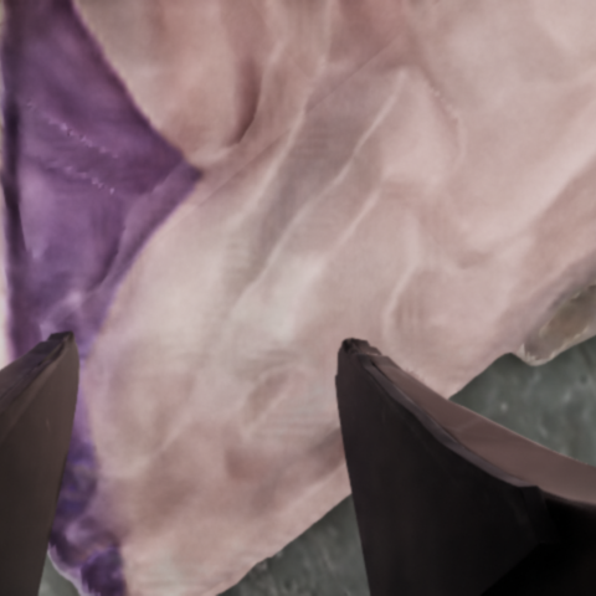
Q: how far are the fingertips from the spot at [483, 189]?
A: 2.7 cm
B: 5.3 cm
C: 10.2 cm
C
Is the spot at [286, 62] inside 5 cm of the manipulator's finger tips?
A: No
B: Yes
A
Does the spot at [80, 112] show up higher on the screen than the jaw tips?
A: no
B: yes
B
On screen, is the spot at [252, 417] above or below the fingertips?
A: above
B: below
B
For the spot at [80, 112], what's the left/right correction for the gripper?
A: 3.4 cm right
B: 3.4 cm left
B
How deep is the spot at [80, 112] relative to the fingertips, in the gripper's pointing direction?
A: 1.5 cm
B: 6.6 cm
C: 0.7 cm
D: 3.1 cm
B
